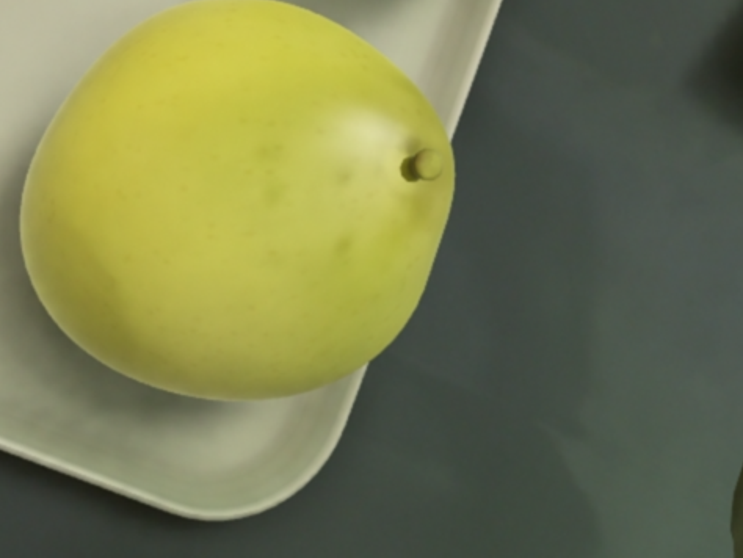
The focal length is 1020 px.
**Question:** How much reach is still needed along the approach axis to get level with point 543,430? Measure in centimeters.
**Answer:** Point 543,430 is 12.7 centimeters ahead.

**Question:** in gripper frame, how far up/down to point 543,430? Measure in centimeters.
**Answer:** The gripper's vertical error to point 543,430, expressed in its own frame, is 10.7 centimeters down.

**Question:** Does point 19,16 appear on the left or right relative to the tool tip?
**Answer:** It's left for point 19,16.

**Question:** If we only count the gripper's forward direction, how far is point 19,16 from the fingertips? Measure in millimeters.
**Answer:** 142 millimeters or so.

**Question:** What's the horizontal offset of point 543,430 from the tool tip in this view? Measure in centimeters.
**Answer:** 7.3 centimeters to the right to line up with point 543,430.

